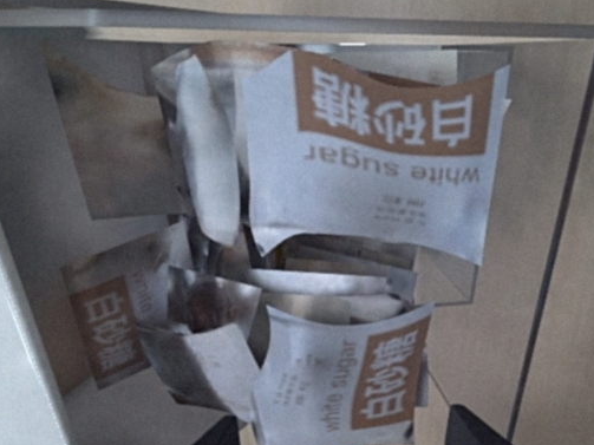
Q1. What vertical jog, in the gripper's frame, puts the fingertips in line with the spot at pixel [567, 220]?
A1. Down: 1.0 cm.

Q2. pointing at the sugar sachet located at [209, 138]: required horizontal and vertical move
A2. Left: 3.4 cm and up: 6.3 cm.

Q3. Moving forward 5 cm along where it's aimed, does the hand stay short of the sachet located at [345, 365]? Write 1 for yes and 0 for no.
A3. 0

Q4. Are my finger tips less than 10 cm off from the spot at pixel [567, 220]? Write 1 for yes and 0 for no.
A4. 0

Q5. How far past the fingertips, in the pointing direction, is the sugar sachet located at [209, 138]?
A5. 3.9 cm.

